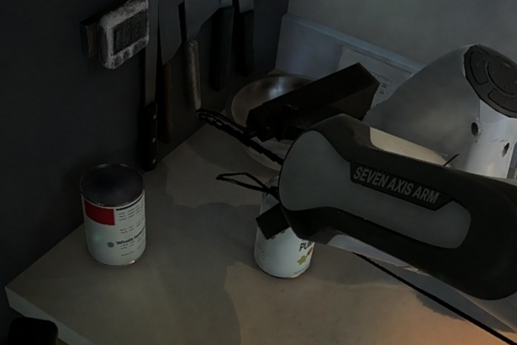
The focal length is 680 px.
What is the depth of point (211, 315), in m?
0.813
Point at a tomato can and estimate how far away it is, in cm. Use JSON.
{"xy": [105, 196], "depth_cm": 78.9}
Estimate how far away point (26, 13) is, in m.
0.648
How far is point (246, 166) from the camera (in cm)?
100.8
